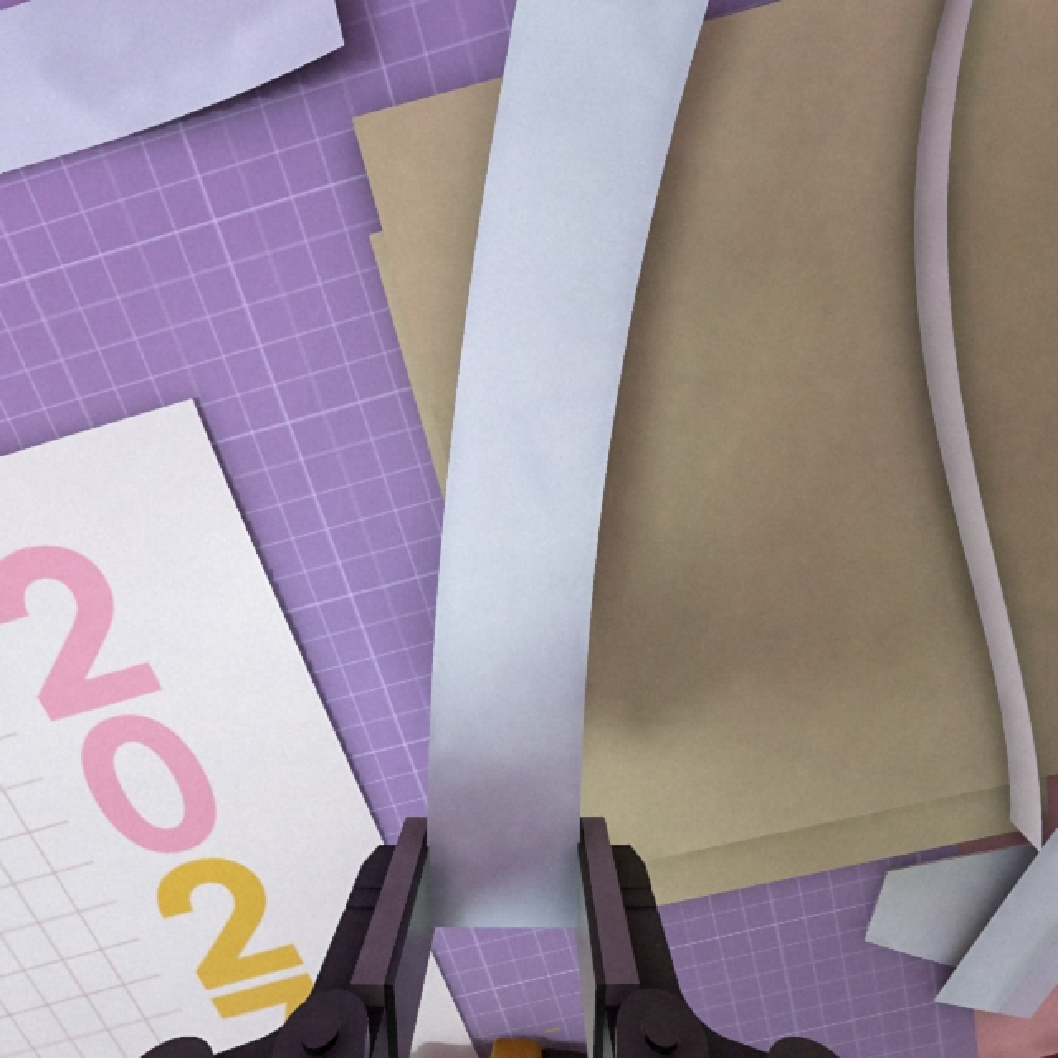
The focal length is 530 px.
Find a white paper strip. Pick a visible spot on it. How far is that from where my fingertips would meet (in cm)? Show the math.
Where the fingertips would meet: pixel (504, 875), depth ≈ 11.1 cm
White paper strip: pixel (521, 713), depth ≈ 10.4 cm
Ahead = object depth - fingertip depth = 10.4 - 11.1 = -0.7 cm
Right of the fingertips ≈ 0.4 cm
Down from the fingertips ≈ -3.7 cm
Straight-line distance = √(ahead² + right² + down²) = √((-0.7)² + 0.4² + (-3.7)²) = 3.8 cm
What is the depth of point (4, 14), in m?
0.118
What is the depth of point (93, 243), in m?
0.129
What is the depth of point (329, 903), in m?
0.172
